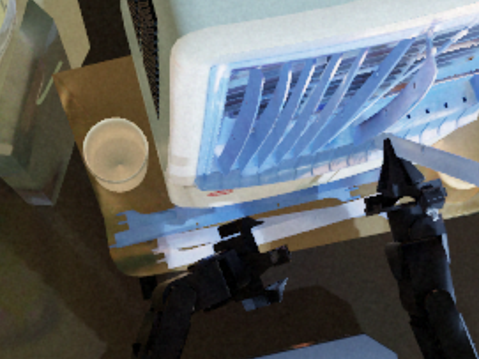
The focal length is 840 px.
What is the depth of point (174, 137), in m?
1.071
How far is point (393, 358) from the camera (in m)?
1.947
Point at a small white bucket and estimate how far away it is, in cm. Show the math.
Position in the image: (126, 145)
Opposite edges: (115, 118), (115, 190)
Apparent size = 190 - 118 = 72 px
True size ≈ 13.2 cm
Distance = focal length · true size / apparent size = 840 · 13.2 / 72 = 154.0 cm
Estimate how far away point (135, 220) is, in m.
1.630
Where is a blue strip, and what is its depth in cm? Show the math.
Position in the image: (142, 234)
Opposite edges: (115, 239), (351, 190)
Apparent size = √((351 - 115)² + (239 - 190)²) = 241 px
True size ≈ 46.7 cm
Distance = focal length · true size / apparent size = 840 · 46.7 / 241 = 162.8 cm
